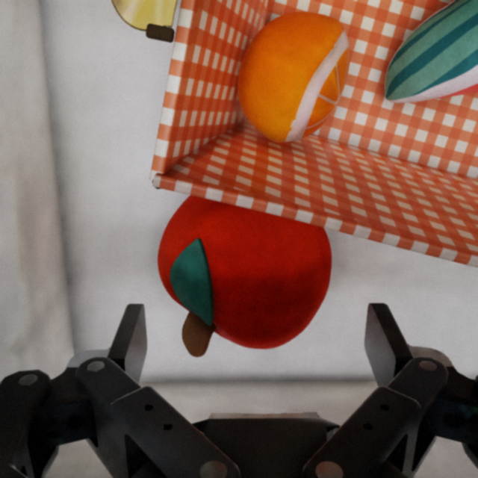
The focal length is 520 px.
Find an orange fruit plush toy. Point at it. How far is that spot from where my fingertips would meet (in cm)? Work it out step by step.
Where the fingertips would meet: pixel (256, 309), depth: about 21.4 cm
Orange fruit plush toy: pixel (290, 94), depth: about 20.3 cm
Forward = object depth - fingertip depth = 20.3 - 21.4 = -1.1 cm
Right of the fingertips: about 1.3 cm
Down from the fingertips: about -8.5 cm
Straight-line distance = sqrt(forward^2 + right^2 + down^2) = sqrt((-1.1)^2 + 1.3^2 + (-8.5)^2) = 8.7 cm
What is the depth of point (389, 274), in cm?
29.1
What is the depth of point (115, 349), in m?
0.169
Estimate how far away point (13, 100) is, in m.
0.222
